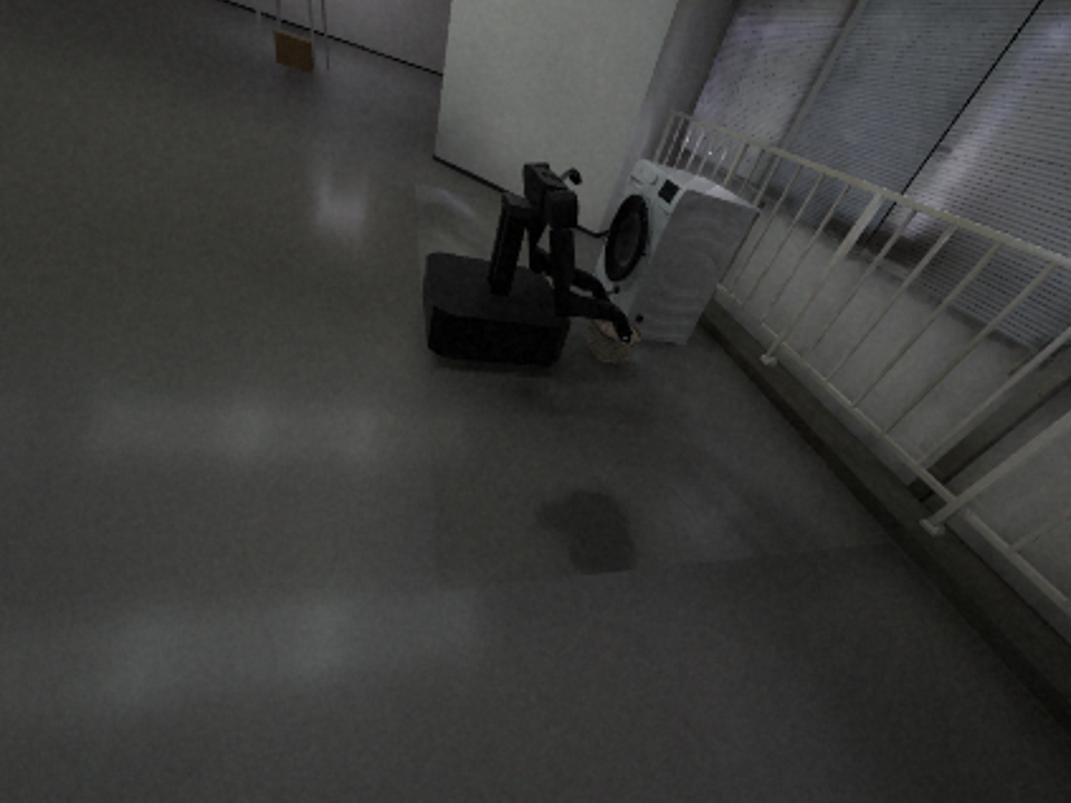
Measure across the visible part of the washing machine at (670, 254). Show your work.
Actual size: about 72.6 cm
Edge pixels: (612, 221), (719, 283)
Size in pixels = sqrt((719 - 612)^2 + (283 - 221)^2) = 124 px
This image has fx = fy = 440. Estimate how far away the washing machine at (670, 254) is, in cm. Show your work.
Depth = focal length * actual size / size in pixels = 440 * 72.6 / 124 = 257.6 cm
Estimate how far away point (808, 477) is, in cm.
203.9
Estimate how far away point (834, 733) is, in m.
1.146
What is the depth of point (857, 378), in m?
2.450
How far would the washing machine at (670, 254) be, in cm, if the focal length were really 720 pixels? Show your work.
Depth = focal length * actual size / size in pixels = 720 * 72.6 / 124 = 421.5 cm
